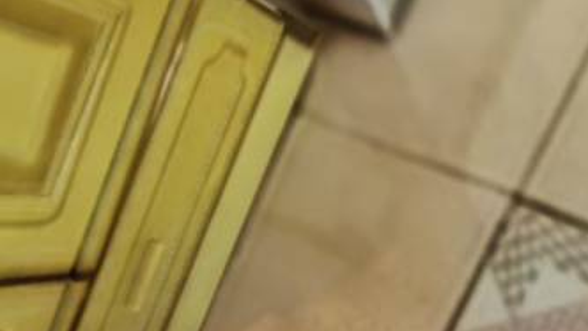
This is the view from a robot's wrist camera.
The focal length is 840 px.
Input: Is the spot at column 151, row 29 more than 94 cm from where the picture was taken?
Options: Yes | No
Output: No
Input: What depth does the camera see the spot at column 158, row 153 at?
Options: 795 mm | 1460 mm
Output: 795 mm
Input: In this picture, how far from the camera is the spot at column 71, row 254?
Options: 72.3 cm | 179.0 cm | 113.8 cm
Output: 72.3 cm
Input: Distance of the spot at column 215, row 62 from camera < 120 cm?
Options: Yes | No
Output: Yes
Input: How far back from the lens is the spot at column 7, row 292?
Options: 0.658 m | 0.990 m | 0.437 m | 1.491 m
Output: 0.658 m
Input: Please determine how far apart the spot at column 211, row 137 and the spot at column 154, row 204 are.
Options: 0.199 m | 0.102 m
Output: 0.102 m
